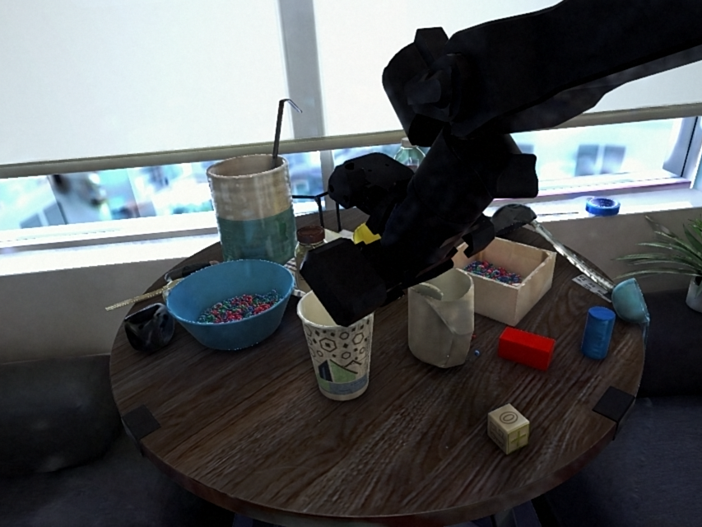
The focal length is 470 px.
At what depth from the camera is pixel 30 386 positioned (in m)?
1.333

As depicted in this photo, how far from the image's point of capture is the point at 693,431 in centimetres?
125.5

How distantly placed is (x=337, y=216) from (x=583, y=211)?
913mm

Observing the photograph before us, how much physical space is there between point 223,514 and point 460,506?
1379 millimetres

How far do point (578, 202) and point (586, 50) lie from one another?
1.505 meters

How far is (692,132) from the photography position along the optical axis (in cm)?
155.0

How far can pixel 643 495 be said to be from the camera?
1122mm

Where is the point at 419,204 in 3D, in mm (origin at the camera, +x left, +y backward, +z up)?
(-48, -335, 42)

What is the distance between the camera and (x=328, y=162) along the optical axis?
1445 mm

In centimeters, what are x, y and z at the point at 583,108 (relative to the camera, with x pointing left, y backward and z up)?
(-12.2, -24.6, 8.1)

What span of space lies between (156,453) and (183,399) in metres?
0.078

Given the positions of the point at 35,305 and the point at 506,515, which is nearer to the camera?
the point at 506,515

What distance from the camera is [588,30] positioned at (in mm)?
183

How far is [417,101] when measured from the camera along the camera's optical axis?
0.928 feet

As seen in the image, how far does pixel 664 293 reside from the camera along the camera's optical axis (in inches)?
59.34

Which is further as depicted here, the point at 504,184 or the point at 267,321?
the point at 267,321

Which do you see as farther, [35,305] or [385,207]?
[35,305]

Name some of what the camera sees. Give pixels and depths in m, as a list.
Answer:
- red block (513, 341): 0.582 m
- blue bowl (246, 314): 0.686 m
